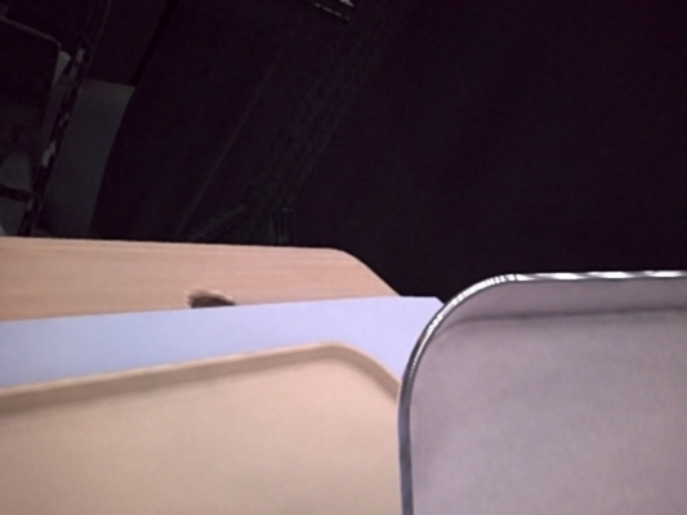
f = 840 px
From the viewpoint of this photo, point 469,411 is 196 millimeters away.
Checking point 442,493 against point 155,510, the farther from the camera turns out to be point 155,510.
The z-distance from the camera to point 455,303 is 177 millimeters.
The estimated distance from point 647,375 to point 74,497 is 226 millimeters.
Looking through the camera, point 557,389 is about 207 millimeters away.
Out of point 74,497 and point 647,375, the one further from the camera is point 74,497.
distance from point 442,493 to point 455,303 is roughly 47 millimeters
